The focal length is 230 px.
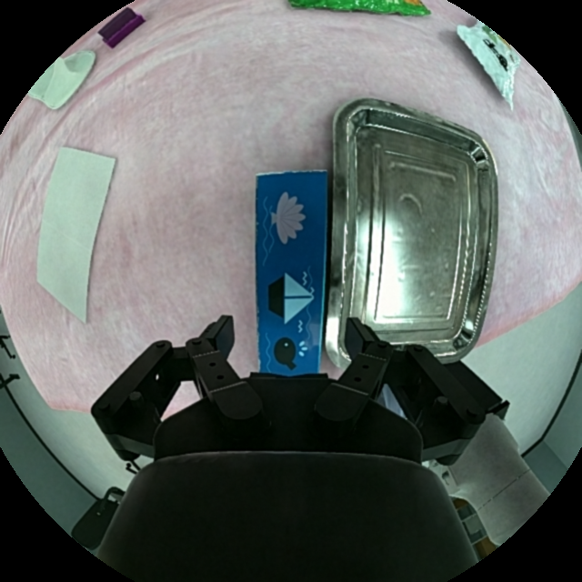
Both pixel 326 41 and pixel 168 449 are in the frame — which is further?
pixel 326 41

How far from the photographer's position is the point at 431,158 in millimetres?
166

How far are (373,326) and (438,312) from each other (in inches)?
3.07

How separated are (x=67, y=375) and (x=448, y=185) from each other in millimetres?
619

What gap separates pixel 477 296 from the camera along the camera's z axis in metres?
0.191

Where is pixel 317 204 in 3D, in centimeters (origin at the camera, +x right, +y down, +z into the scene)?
(1.7, -5.6, 13.8)

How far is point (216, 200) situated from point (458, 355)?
0.300 meters

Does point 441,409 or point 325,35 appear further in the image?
point 325,35

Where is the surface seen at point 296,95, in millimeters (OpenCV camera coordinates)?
(5, -182, 156)

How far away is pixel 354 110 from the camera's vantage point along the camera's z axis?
146 mm

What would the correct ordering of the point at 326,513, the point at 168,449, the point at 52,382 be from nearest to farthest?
1. the point at 326,513
2. the point at 168,449
3. the point at 52,382

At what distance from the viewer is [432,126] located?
0.147 meters

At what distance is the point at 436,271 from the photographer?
0.638 ft

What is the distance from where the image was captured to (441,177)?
0.559 feet

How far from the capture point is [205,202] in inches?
7.22

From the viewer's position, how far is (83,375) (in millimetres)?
242

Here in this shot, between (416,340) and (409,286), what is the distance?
0.204 ft

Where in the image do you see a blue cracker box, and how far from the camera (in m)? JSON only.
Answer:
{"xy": [279, 336], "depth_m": 0.161}

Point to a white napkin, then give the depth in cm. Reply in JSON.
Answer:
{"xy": [65, 201], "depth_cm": 17.3}
